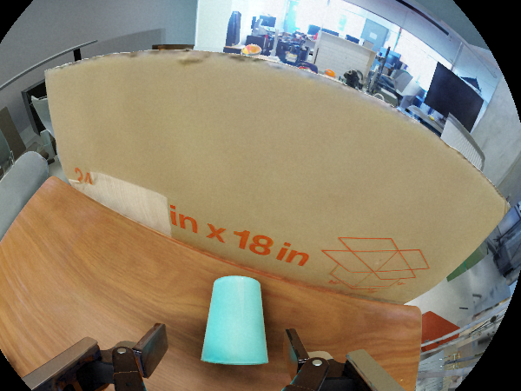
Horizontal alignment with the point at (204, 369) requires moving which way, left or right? Left.
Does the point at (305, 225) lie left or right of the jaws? Right.
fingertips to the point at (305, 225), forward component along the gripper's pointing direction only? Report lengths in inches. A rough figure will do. Roughly 2 in.
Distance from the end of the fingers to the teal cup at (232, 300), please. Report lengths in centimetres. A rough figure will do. Roughly 3 cm.
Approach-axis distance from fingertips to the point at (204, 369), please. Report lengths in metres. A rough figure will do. Roughly 0.01 m.
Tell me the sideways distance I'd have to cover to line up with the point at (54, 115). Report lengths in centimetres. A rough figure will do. 25 cm to the left.
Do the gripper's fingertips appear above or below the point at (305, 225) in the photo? Below.
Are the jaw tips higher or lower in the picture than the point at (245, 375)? Higher.
